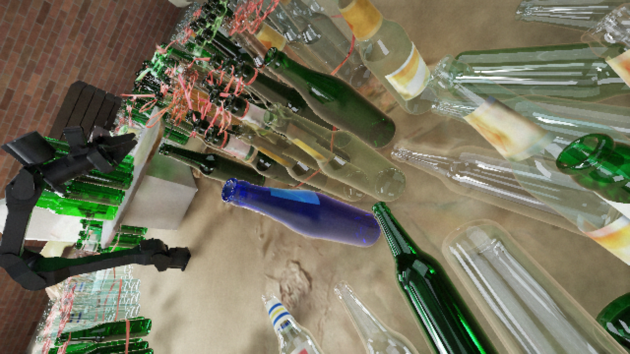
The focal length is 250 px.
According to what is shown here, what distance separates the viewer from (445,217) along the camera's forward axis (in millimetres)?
360

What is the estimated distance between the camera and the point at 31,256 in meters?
0.668

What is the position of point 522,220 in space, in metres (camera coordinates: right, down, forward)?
(0.254, 0.054, 0.302)

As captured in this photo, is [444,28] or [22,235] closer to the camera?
[444,28]

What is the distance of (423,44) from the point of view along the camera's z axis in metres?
0.478

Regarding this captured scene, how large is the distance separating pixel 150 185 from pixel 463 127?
39.24 inches

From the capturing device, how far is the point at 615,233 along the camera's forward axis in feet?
0.563

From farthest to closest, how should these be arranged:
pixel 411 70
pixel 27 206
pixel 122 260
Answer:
pixel 122 260, pixel 27 206, pixel 411 70

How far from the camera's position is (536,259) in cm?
28.3

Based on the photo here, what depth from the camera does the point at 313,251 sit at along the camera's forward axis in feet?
1.669

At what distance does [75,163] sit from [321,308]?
68.1cm

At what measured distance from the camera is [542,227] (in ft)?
0.943

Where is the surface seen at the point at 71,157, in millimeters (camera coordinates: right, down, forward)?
(-596, -47, 603)

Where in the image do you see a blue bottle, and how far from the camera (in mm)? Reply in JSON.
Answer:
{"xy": [337, 220], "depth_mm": 331}

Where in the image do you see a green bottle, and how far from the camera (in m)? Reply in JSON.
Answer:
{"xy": [428, 304], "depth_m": 0.284}

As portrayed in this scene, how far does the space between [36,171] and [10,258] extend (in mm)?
217

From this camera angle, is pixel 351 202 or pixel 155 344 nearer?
pixel 351 202

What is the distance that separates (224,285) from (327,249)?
1.229ft

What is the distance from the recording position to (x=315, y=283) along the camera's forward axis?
0.481m
